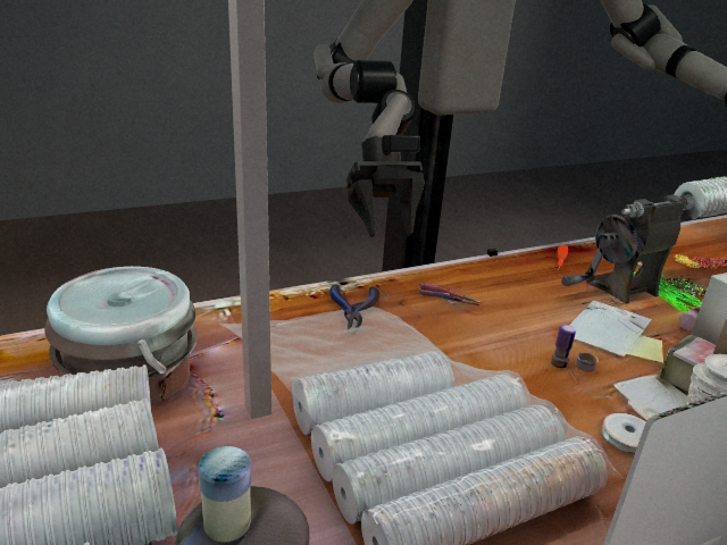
**How far does the blue handled pliers seen at (340,299) sit from the white ribbed cylinder seen at (543,489)? Reply in plain English.**
Straight-line distance, the white ribbed cylinder seen at (543,489) to the blue handled pliers seen at (340,299): 43.4 cm.

**What's the depth of the white ribbed cylinder seen at (543,489) in this frame? Answer in a sentence.**
Measured from the camera, the white ribbed cylinder seen at (543,489) is 57.0 cm away.

**Any idea how far pixel (387,5) is from the black hand winder seen at (650,229)? Answer in a sentence.**
Measured in 3D, the distance from pixel (387,5) to the black hand winder seen at (650,229) is 59.6 cm.

**I need the depth offset of pixel (418,30) relative to the white rectangular sheet seen at (606,335), please. Answer in a sentence.**
The depth of pixel (418,30) minus the depth of the white rectangular sheet seen at (606,335) comes out to 48.5 cm.

**Estimate the distance that separates the white rectangular sheet seen at (606,335) and pixel (418,30). Answer in a sentence.**
The real-world distance between the white rectangular sheet seen at (606,335) and pixel (418,30) is approximately 82.0 cm.

**Please verify whether the lens is less than 100 cm from pixel (158,345). Yes or no?**
Yes.

